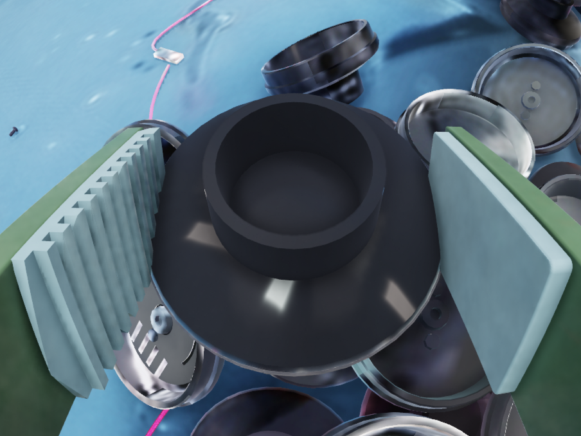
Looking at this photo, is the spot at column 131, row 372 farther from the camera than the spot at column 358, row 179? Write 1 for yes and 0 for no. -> 1
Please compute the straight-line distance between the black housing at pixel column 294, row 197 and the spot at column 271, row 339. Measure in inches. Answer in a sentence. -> A string stretched from the black housing at pixel column 294, row 197 to the spot at column 271, row 339 would measure 1.1 inches.
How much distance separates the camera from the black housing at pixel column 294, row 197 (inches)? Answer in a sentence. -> The range from the camera to the black housing at pixel column 294, row 197 is 3.1 inches.
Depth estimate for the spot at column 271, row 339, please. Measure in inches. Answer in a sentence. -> The distance from the camera to the spot at column 271, row 339 is 2.6 inches.
